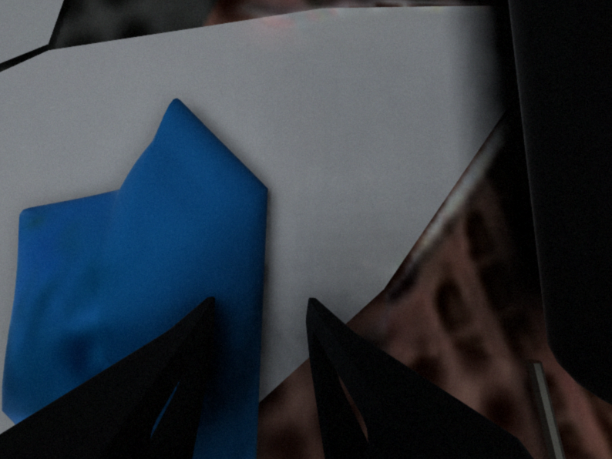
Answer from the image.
How far from the camera would you say pixel <112, 342> is in m? Round it.
Answer: It's roughly 0.08 meters from the lens.
How far from the camera would you say pixel <15, 186> is in m? Round it.
Answer: It's roughly 0.12 meters from the lens.
How far from the camera would you say pixel <112, 152> is in m? Round it.
Answer: It's roughly 0.13 meters from the lens.
How far from the camera would you say pixel <91, 118> is in m? Round it.
Answer: It's roughly 0.13 meters from the lens.
How far from the camera would you say pixel <308, 83> is in m? Round it.
Answer: It's roughly 0.16 meters from the lens.
How far from the camera would you say pixel <529, 8> is in m? Round it.
Answer: It's roughly 0.13 meters from the lens.
